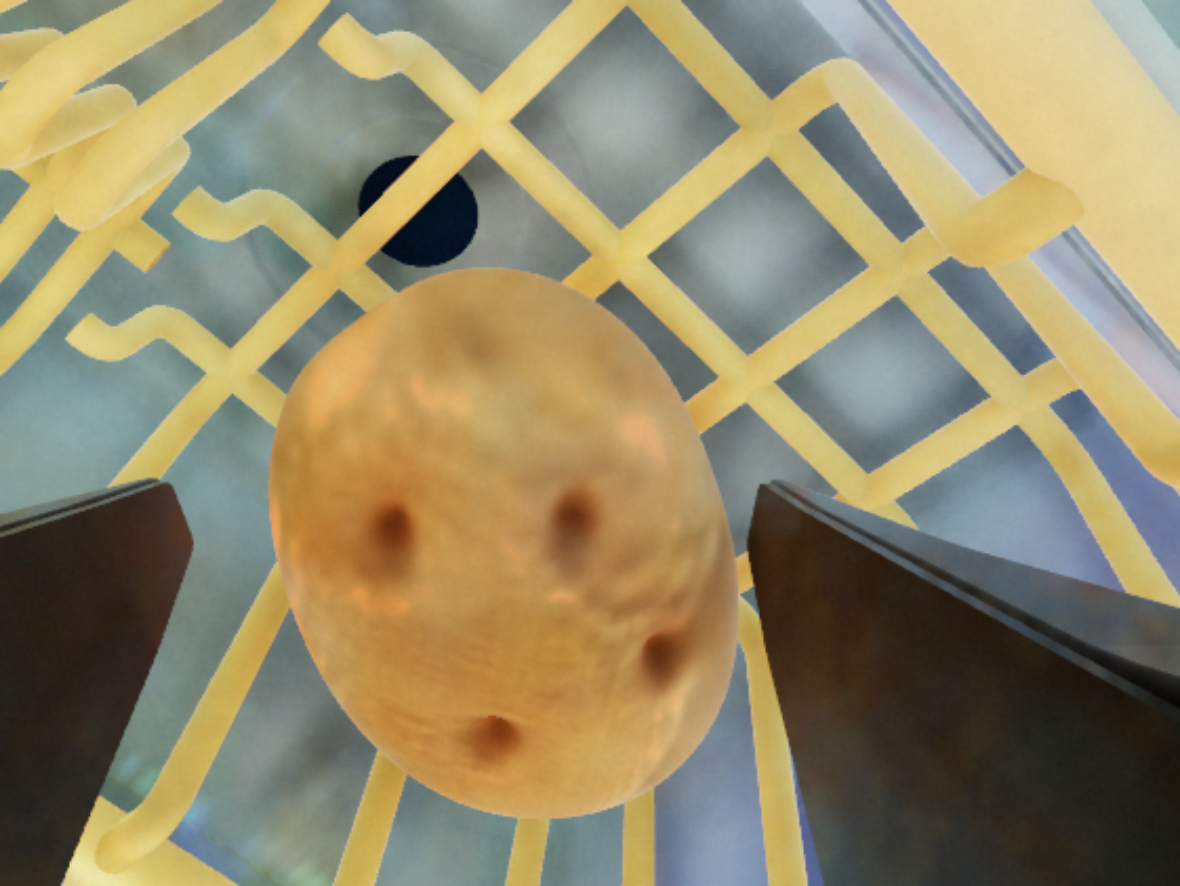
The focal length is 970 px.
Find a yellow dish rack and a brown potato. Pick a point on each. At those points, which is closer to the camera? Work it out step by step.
Yellow dish rack: at (1162, 230), depth ≈ 5.9 cm
Brown potato: at (575, 584), depth ≈ 10.4 cm
Comparison: 5.9 < 10.4
Closer: yellow dish rack
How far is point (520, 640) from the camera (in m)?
0.104
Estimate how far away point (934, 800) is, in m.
0.061
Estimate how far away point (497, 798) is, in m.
0.116
